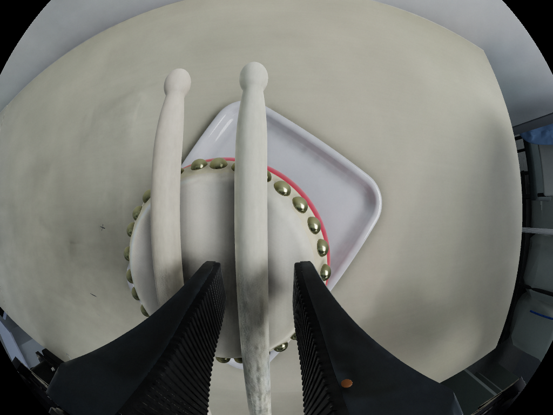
The photo places the spot at (x=454, y=71) at a depth of 21.4 cm.
From the viewpoint of this photo, the wooden drumstick at pixel (x=164, y=138) is 8.3 cm away.
The distance from the camera to the spot at (x=473, y=205) is 21.1 cm.
